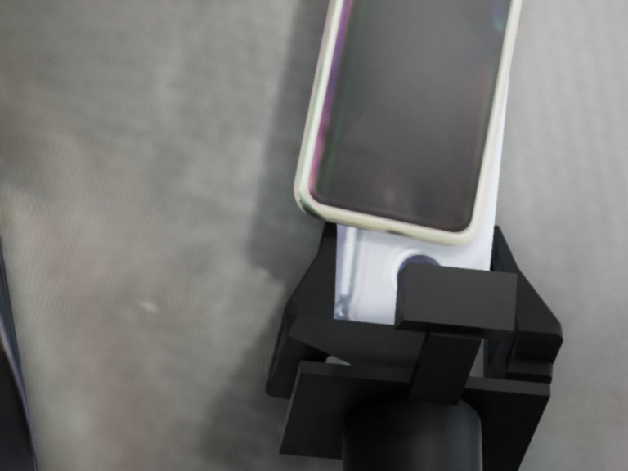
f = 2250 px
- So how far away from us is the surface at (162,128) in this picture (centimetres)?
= 99.4
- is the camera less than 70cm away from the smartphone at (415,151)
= nope
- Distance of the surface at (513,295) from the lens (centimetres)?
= 84.8
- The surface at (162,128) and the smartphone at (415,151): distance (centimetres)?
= 11.7
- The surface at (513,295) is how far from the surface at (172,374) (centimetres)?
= 19.2
